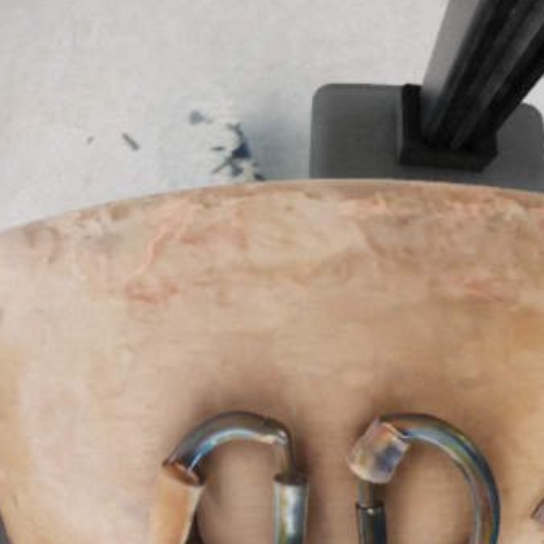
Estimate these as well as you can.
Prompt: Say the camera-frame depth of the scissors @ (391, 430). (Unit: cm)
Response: Roughly 10.4 centimeters from the viewpoint.

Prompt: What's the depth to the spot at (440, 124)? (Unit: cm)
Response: Its depth is about 46.7 centimeters.

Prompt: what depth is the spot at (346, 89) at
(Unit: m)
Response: Maybe 0.675 meters.

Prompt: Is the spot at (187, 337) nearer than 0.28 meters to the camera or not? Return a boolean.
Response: true

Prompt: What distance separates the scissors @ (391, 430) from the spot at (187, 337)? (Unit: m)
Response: ~0.077 meters

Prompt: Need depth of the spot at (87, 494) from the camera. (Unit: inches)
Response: Estimated at 5.4 inches.

